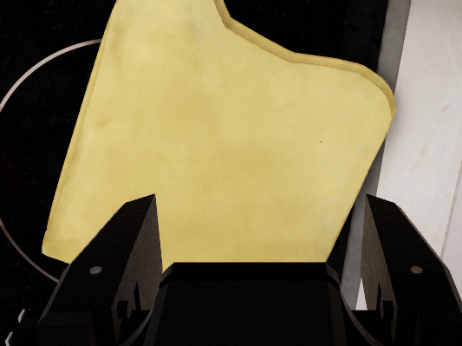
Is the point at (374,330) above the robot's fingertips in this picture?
nope
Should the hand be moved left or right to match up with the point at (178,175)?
left
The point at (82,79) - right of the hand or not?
nope
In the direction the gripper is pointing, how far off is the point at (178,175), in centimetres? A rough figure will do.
7 cm
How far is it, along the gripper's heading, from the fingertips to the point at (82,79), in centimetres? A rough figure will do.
7 cm
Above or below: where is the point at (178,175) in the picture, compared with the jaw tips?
above
